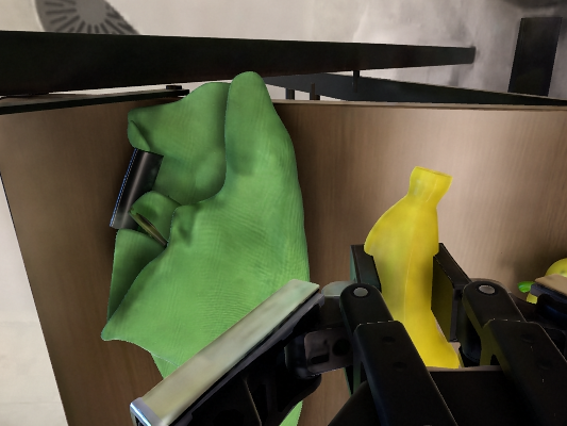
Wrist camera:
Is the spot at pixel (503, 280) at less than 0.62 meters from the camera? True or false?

True

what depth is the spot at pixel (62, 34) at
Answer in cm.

22.9 centimeters

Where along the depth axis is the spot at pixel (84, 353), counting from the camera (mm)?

290 millimeters

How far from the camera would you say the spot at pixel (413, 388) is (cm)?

7.8 centimeters

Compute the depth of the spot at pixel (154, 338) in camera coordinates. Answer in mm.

230 millimeters

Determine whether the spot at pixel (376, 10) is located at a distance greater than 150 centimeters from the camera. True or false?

False

